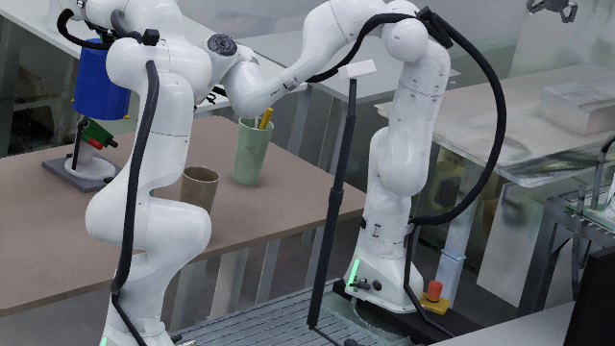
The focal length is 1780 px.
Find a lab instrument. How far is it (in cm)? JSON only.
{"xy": [91, 172], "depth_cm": 435.0}
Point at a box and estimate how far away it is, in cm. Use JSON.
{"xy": [559, 108], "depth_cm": 560.1}
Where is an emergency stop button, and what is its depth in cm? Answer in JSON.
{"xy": [428, 302], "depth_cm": 431.5}
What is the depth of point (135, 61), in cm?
360.9
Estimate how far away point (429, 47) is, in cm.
411.6
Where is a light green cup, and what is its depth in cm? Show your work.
Position in the image: (246, 162)
Opposite edges: (235, 149), (266, 153)
Size in pixels = √((266 - 235)² + (153 - 149)²) = 31 px
Real size ≈ 7.8 cm
Distance from the camera = focal length · real size / size in pixels = 1780 · 7.8 / 31 = 447.9 cm
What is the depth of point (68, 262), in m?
3.93
